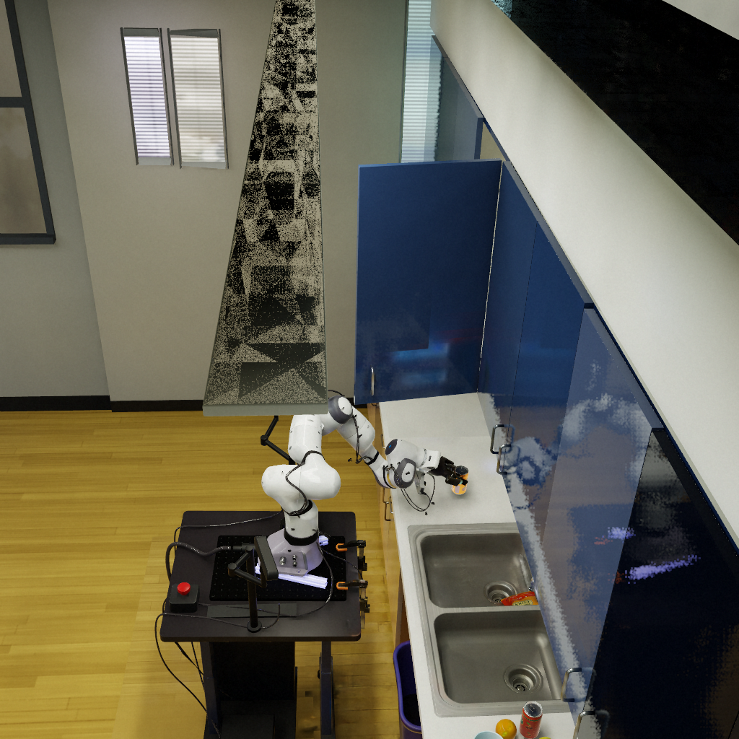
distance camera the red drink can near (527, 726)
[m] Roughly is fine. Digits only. 2.5
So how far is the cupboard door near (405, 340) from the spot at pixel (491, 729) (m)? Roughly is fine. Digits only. 1.2
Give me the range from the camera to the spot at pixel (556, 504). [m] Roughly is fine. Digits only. 2.1
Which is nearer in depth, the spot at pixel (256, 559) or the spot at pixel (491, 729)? spot at pixel (491, 729)
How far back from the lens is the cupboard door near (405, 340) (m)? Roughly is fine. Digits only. 2.9
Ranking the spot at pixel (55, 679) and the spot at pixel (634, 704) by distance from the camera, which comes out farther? spot at pixel (55, 679)
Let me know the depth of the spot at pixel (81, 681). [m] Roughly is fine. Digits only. 3.7
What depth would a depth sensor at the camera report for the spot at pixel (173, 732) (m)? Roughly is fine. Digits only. 3.5
